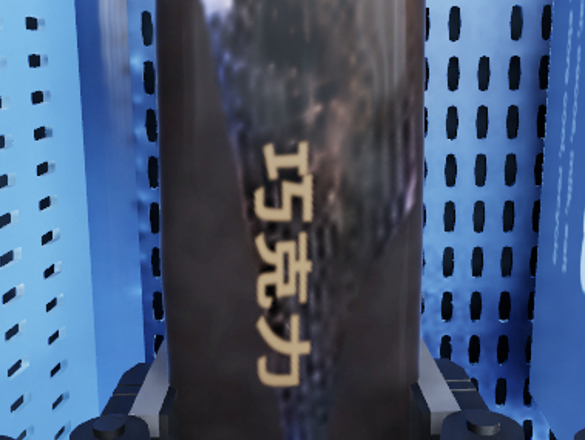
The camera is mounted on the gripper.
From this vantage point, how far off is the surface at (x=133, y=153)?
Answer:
I'd estimate 178 mm.
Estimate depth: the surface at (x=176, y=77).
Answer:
117 mm.
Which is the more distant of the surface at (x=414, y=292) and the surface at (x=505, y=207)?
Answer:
The surface at (x=505, y=207) is more distant.
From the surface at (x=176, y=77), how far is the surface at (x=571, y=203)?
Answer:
Somewhere around 91 mm.
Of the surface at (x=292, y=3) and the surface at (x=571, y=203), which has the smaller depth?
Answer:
The closer one is the surface at (x=292, y=3).
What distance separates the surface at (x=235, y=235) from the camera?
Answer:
About 122 mm from the camera.
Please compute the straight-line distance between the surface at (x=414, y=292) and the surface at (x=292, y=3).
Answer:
Around 53 mm.
